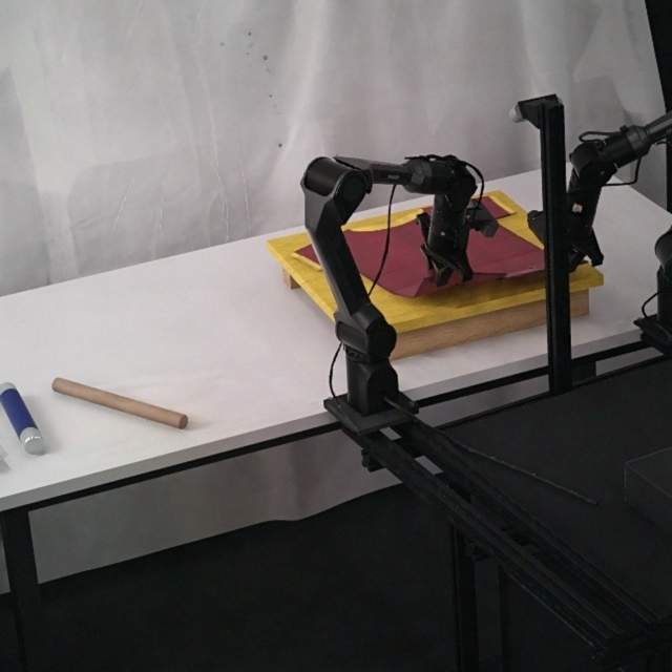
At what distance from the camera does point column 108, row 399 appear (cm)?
roughly 423cm
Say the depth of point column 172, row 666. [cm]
roughly 487cm
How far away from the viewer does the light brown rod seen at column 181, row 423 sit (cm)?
roughly 415cm
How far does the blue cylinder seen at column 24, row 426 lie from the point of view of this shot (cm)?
roughly 413cm
